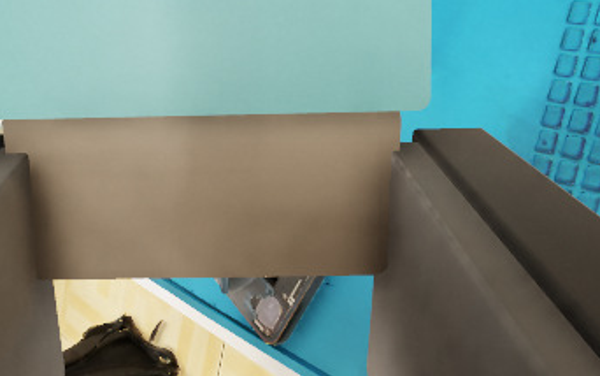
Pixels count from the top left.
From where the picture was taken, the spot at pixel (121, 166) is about 0.058 m away.
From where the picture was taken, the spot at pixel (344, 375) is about 0.265 m away.
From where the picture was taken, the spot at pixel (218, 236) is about 0.060 m away.
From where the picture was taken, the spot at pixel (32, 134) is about 0.057 m away.
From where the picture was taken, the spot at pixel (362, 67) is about 0.057 m away.
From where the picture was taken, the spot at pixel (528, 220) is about 0.045 m away.
